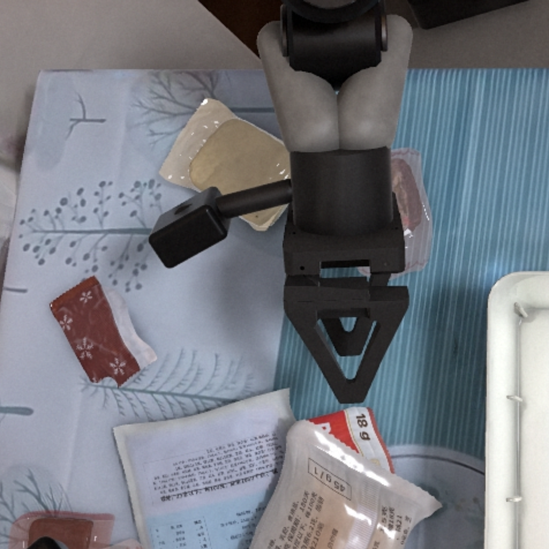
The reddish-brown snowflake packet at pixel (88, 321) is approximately 5 centimetres in width.
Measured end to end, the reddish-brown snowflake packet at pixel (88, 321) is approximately 8 centimetres.
